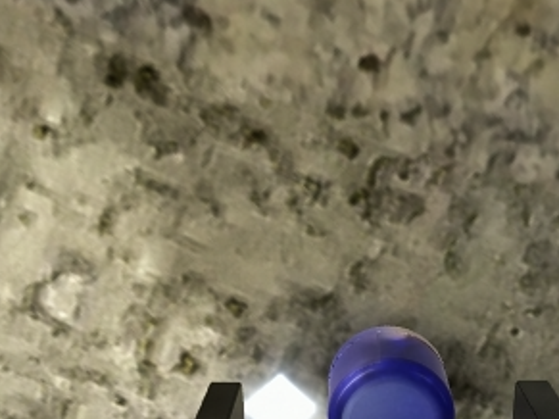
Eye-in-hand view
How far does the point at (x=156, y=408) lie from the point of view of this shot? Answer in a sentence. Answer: Measured from the camera, the point at (x=156, y=408) is 18 cm away.
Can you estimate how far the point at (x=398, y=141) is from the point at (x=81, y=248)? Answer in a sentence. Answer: The 3D distance between the point at (x=81, y=248) and the point at (x=398, y=141) comes to 8 cm.
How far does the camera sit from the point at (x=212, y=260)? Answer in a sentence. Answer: In this image, the depth of the point at (x=212, y=260) is roughly 17 cm.
